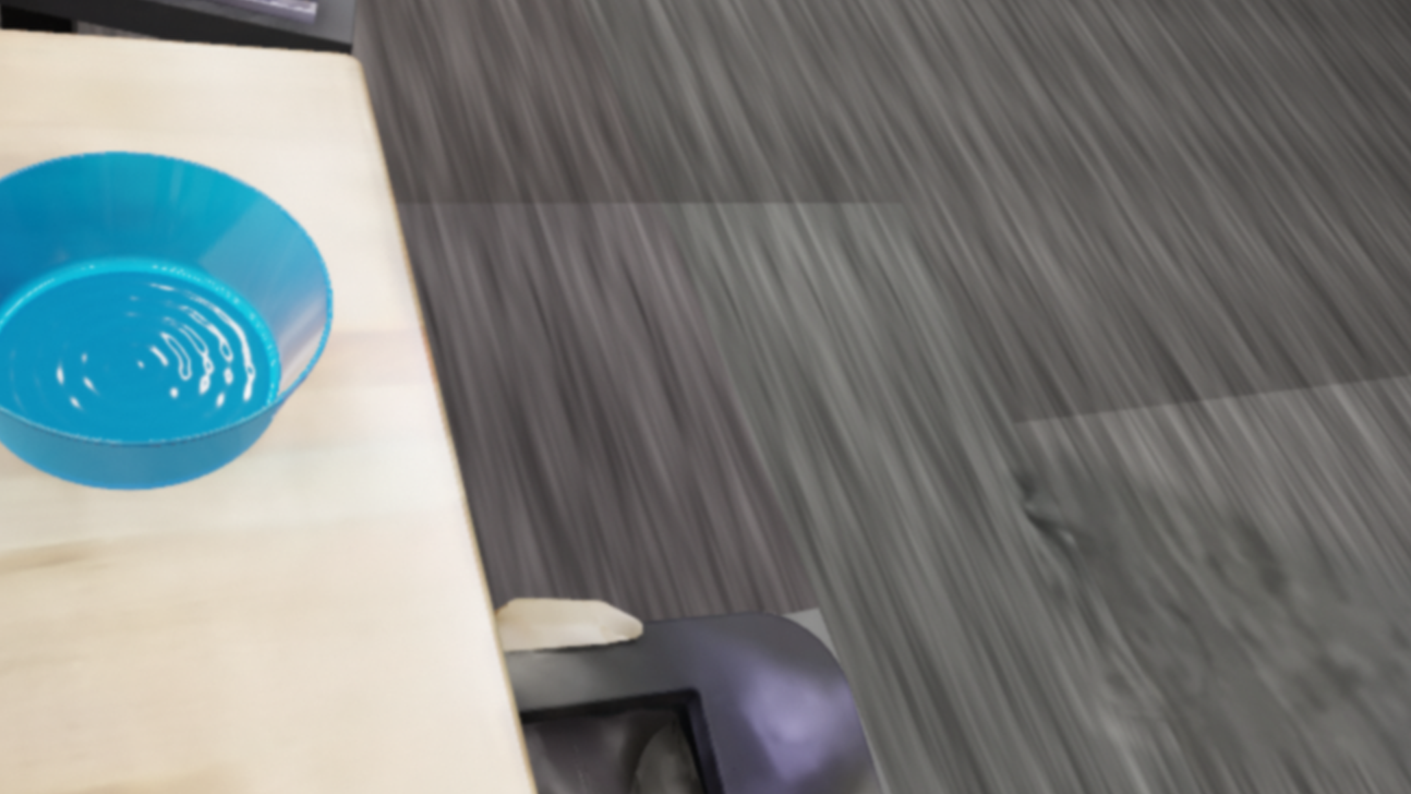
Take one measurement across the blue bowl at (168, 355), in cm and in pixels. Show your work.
Actual span ≈ 12.0 cm
Edge pixels: (34, 164), (236, 459)
Span in the image = √((236 − 34)² + (459 − 164)²) = 358 px
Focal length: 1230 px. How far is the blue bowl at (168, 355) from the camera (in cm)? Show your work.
Depth = focal length × actual span / span in the image = 1230 × 12.0 / 358 = 41.2 cm
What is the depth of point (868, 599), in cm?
172.3
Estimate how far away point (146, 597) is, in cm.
39.1
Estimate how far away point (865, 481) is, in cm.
184.7
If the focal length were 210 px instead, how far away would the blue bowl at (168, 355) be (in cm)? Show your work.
Depth = focal length × actual span / span in the image = 210 × 12.0 / 358 = 7.0 cm
